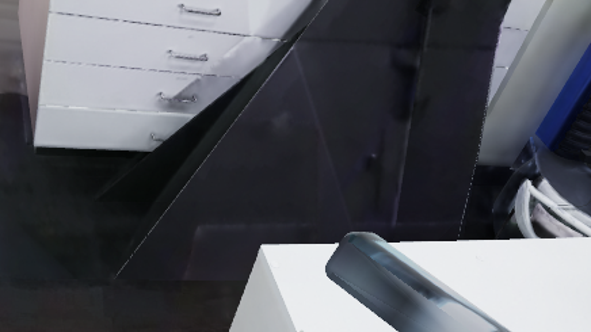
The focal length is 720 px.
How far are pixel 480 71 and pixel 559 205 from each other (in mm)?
499

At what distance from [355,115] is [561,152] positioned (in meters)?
0.88

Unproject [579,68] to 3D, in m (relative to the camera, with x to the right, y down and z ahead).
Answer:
(0.955, -0.328, 2.419)

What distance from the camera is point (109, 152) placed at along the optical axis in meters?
2.31

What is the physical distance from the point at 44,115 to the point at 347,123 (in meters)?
0.85

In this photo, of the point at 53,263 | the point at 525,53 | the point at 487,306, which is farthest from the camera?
the point at 525,53

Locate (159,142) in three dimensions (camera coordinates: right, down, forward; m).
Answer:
(-0.418, -0.071, 2.216)

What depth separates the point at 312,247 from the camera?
33.76 inches

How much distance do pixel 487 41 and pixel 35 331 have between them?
1.48 metres

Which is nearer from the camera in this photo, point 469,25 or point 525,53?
point 469,25

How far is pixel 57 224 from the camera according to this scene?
2.02 metres

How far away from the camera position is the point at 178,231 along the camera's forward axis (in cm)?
196.2

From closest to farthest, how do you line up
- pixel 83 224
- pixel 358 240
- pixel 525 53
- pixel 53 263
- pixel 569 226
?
pixel 358 240, pixel 53 263, pixel 83 224, pixel 569 226, pixel 525 53

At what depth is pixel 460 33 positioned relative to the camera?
210.9cm

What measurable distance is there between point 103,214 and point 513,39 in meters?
1.45

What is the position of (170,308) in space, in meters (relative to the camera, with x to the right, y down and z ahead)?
(-0.332, 0.378, 1.908)

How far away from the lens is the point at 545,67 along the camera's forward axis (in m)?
2.57

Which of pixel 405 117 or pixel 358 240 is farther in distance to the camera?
pixel 405 117

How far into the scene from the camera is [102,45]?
76.57 inches

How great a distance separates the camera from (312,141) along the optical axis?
2045mm

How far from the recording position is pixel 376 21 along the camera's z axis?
203.0 centimetres

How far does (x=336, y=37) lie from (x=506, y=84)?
0.86 m
